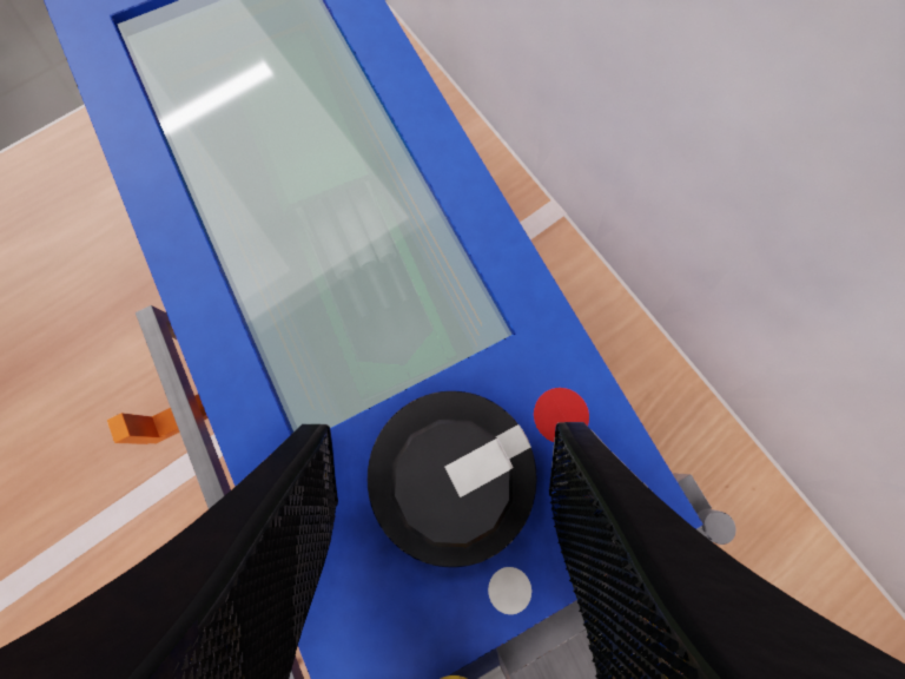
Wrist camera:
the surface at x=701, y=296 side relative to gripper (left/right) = Right.
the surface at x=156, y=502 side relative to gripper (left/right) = Left.
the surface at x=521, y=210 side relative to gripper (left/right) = Right.
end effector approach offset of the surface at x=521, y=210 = 7 inches.
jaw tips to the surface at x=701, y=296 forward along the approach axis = 4 inches.
